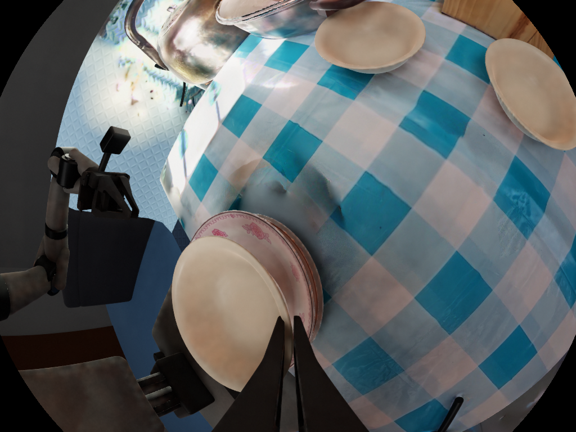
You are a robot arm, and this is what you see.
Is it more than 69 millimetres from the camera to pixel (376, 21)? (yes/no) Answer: Yes
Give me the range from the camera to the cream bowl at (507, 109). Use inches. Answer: I'd estimate 3.6 inches.
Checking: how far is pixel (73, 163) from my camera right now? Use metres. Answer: It's about 0.234 metres away.
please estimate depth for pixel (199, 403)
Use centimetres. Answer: Roughly 33.8 centimetres from the viewpoint.
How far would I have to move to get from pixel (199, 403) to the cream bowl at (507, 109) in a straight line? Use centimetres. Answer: Roughly 69.6 centimetres.
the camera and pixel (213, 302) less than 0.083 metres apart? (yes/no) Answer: No
